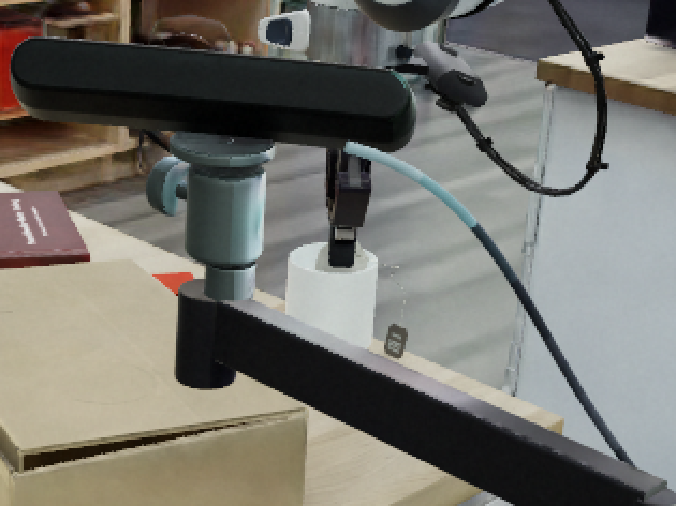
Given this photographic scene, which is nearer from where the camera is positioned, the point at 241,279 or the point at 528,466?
the point at 528,466

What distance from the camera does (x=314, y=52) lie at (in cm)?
125.9

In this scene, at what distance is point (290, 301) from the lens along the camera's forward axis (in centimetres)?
134.2

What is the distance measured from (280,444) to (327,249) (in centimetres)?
31.3

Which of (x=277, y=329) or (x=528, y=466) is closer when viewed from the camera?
(x=528, y=466)

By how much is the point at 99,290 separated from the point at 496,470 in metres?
0.718

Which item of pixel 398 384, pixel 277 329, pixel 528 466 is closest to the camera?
pixel 528 466

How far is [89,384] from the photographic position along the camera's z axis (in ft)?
3.490

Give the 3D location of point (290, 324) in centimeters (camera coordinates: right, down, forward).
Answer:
(-2.0, 3.0, 64.1)

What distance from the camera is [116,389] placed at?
106.1 centimetres

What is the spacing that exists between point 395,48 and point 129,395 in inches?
15.00

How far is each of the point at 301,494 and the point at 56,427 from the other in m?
0.188

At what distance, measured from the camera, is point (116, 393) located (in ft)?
3.460

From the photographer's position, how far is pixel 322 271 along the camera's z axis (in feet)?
4.396

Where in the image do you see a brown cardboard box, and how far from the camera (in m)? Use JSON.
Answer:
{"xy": [76, 417], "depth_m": 1.014}

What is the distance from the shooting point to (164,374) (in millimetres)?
1093

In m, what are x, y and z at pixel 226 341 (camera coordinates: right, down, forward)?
(-0.048, 0.038, 0.662)

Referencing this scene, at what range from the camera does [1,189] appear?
174.4 cm
